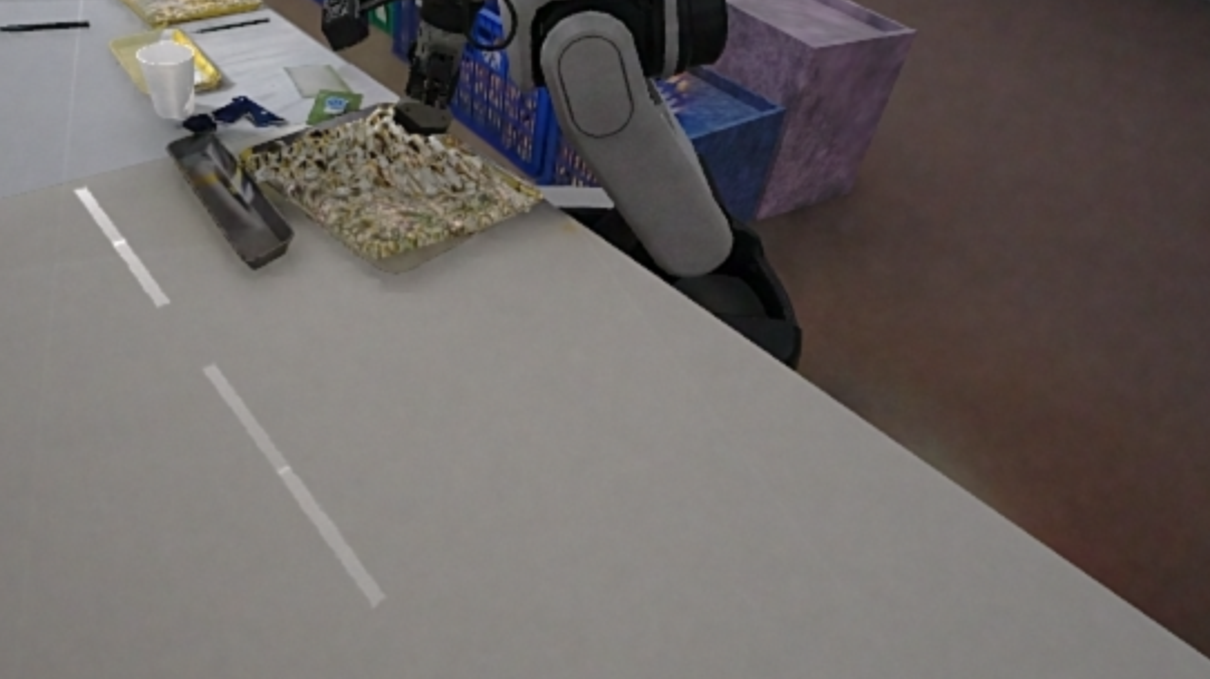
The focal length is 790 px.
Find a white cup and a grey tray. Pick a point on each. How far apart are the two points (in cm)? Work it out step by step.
White cup: at (170, 72), depth ≈ 99.1 cm
Grey tray: at (199, 155), depth ≈ 97.2 cm
Offset across the image ≈ 11.5 cm
Depth offset = 99.1 − 97.2 = 1.9 cm
Distance = √(offset across the image² + depth offset²) = √(11.5² + 1.9²) = 11.7 cm
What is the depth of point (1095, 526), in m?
1.593
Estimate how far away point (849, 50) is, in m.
2.124
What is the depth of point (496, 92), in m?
2.536
